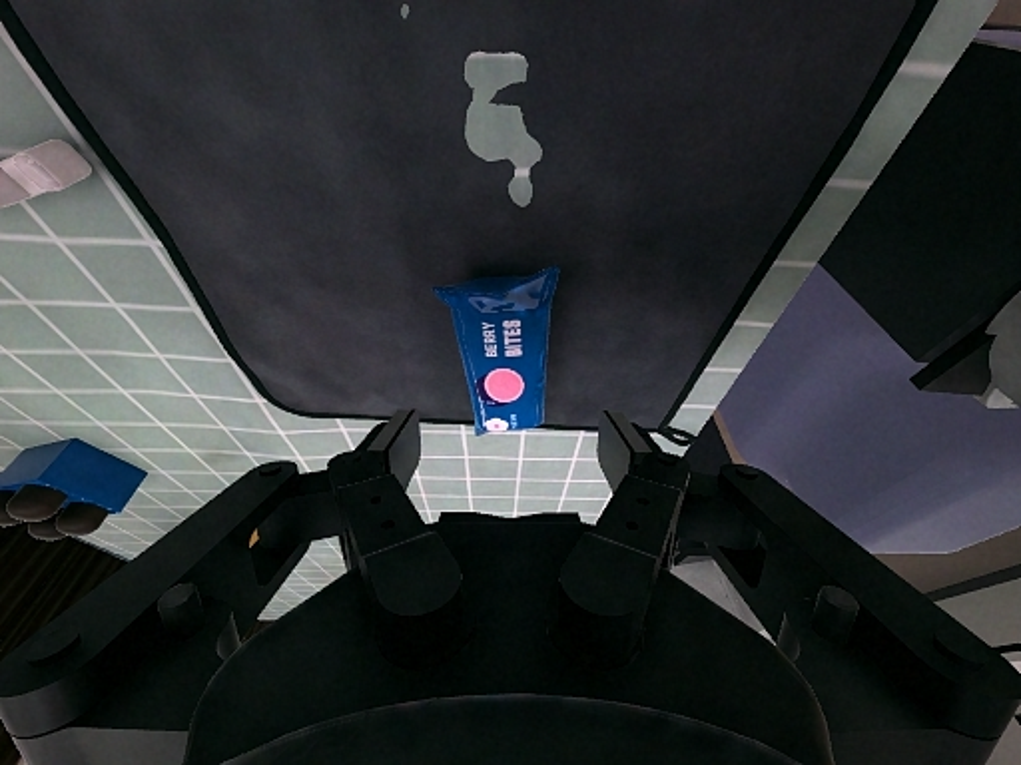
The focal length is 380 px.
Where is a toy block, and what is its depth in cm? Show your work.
Location: (82, 471)
Edge pixels: (73, 438), (73, 535)
Span in the image = 535 - 438 = 97 px
True span ≈ 7.7 cm
Depth = focal length * true span / span in the image = 380 * 7.7 / 97 = 30.2 cm
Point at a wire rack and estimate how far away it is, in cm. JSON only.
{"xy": [40, 162], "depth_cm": 14.2}
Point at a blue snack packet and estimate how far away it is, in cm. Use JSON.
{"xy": [499, 343], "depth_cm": 18.8}
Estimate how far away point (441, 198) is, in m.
0.168
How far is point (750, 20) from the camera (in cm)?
12.4
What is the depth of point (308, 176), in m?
0.161
